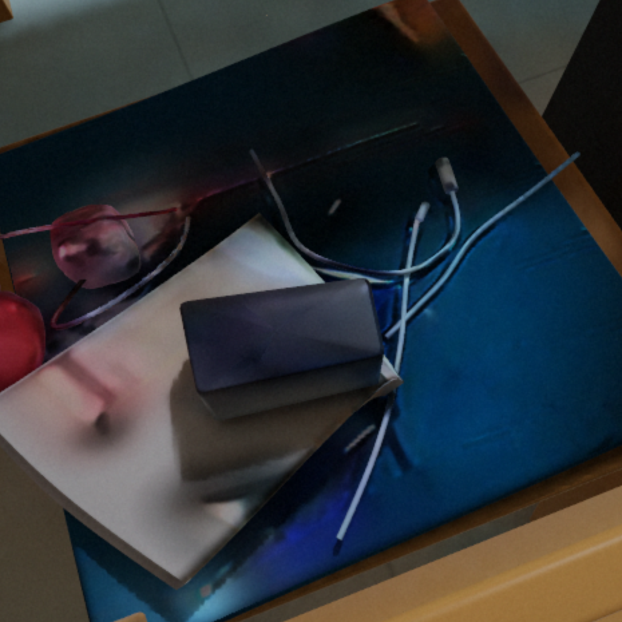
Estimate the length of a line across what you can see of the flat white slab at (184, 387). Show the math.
Physical span ≈ 14.8 cm
Opposite edges: (117, 315), (278, 489)
Span in pixels = √((278 − 117)² + (489 − 315)²) = 237 px
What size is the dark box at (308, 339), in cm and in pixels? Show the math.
Physical span ≈ 10.2 cm
Opposite edges: (190, 363), (379, 325)
Span in pixels = √((379 − 190)² + (363 − 325)²) = 193 px
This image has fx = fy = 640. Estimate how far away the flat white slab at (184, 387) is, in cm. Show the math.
Depth = focal length × physical span ÷ span in pixels = 640 × 14.8 ÷ 237 = 40.0 cm
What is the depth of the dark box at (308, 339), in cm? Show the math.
Depth = focal length × physical span ÷ span in pixels = 640 × 10.2 ÷ 193 = 33.8 cm
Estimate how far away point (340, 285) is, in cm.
35.2
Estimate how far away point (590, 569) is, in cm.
18.2
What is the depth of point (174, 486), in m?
0.366
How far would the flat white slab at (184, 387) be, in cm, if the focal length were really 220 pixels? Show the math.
Depth = focal length × physical span ÷ span in pixels = 220 × 14.8 ÷ 237 = 13.7 cm
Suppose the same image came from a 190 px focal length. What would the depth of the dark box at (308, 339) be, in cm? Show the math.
Depth = focal length × physical span ÷ span in pixels = 190 × 10.2 ÷ 193 = 10.0 cm
